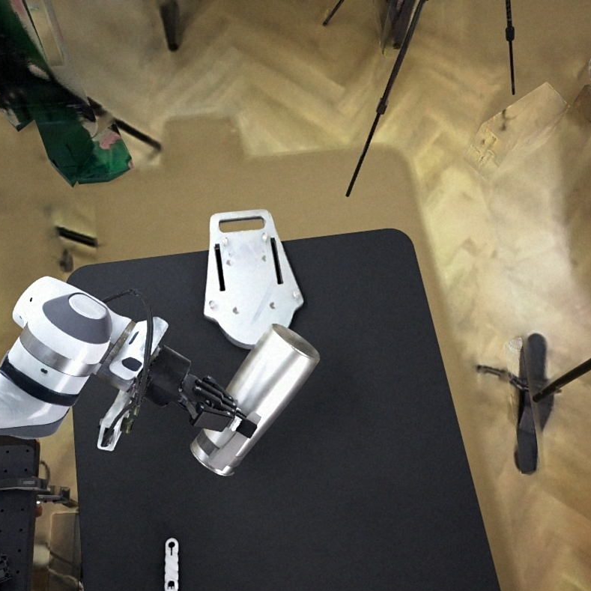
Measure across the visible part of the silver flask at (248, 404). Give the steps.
Real size ≈ 24.3 cm
Opposite edges: (204, 466), (300, 335)
Size in the image = sqrt((300 - 204)^2 + (466 - 335)^2) = 162 px
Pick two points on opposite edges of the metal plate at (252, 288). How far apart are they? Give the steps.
Real size ≈ 17.1 cm
Opposite edges: (205, 292), (288, 260)
Size in the image = sqrt((288 - 205)^2 + (292 - 260)^2) = 89 px
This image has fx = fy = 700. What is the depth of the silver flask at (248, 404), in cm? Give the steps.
Distance from the camera = focal length * real size / size in the image = 700 * 24.3 / 162 = 105.0 cm
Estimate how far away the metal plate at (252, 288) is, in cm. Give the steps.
Distance from the camera = focal length * real size / size in the image = 700 * 17.1 / 89 = 134.5 cm
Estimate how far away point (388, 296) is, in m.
1.374
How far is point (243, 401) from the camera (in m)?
1.026
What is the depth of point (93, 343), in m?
0.825
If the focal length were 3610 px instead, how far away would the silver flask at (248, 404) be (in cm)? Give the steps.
Distance from the camera = focal length * real size / size in the image = 3610 * 24.3 / 162 = 541.5 cm
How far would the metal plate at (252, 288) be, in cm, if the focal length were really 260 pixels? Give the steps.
Distance from the camera = focal length * real size / size in the image = 260 * 17.1 / 89 = 50.0 cm
